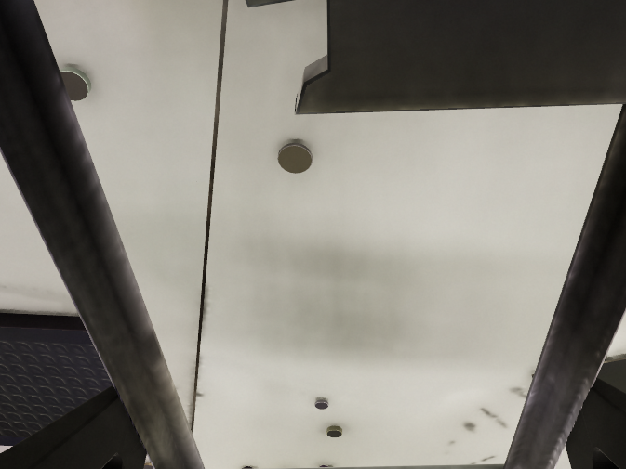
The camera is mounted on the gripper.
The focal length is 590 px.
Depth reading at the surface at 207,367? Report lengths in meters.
0.216 metres

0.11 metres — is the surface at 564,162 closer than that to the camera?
no

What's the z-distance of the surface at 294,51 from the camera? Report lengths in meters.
0.131 metres

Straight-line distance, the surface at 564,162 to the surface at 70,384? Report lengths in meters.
0.183 metres

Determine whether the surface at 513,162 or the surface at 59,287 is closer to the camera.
the surface at 513,162

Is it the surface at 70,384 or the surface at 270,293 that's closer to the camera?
the surface at 270,293

